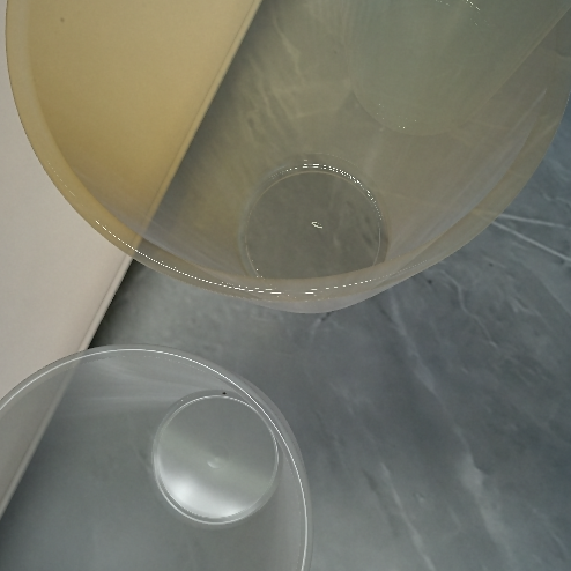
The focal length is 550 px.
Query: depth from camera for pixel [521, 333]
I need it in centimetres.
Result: 21.1 cm
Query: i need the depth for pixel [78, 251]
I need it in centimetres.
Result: 22.4 cm
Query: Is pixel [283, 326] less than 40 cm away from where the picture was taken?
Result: yes
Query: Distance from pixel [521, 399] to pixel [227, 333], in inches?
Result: 4.6 in
